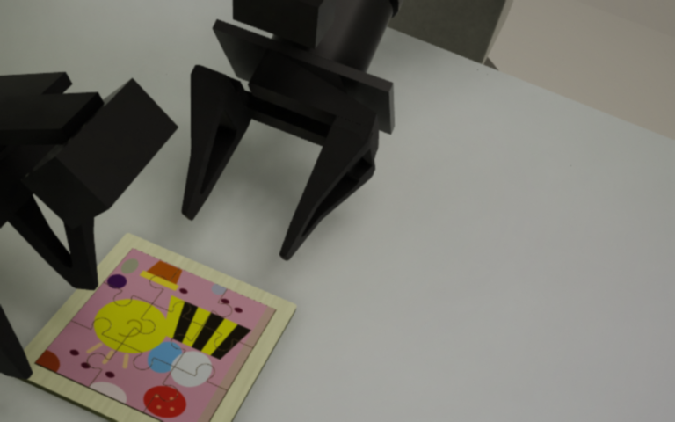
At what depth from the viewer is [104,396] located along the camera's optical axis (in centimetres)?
38.6

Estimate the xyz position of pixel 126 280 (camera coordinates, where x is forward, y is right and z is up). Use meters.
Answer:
(0.437, -0.116, -0.038)

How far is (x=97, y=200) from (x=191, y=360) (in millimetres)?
186

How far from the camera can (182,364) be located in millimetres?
407

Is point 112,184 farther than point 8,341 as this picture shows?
No

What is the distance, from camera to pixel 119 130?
25.3cm

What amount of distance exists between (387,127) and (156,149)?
222 mm

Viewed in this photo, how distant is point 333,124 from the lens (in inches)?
16.10

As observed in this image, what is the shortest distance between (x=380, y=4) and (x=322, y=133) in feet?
0.26

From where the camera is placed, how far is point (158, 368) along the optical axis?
40.2 cm

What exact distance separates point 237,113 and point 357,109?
0.08 m

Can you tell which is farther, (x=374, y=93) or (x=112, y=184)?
(x=374, y=93)

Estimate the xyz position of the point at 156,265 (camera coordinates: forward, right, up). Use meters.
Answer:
(0.449, -0.102, -0.030)

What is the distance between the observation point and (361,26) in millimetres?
435

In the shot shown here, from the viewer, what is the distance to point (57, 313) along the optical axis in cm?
41.4

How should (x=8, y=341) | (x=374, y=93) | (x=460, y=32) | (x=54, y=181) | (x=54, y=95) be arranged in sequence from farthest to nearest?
(x=460, y=32) > (x=374, y=93) > (x=8, y=341) > (x=54, y=95) > (x=54, y=181)

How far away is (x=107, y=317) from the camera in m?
0.42
